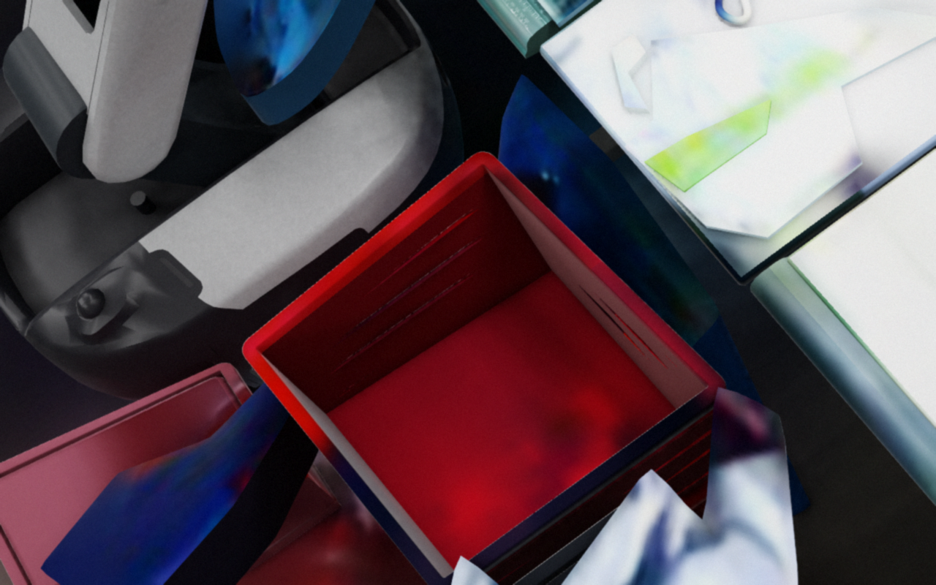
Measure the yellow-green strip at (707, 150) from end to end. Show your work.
Real span ≈ 13.2 cm
Edge pixels: (664, 177), (769, 113)
Apparent span = √((769 − 664)² + (177 − 113)²) = 123 px
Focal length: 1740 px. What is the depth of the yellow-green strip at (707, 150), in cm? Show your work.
Distance = focal length × real span ÷ apparent span = 1740 × 13.2 ÷ 123 = 186.7 cm
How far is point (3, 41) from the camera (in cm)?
312.5
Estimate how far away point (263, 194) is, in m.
2.422
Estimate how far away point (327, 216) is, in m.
2.413
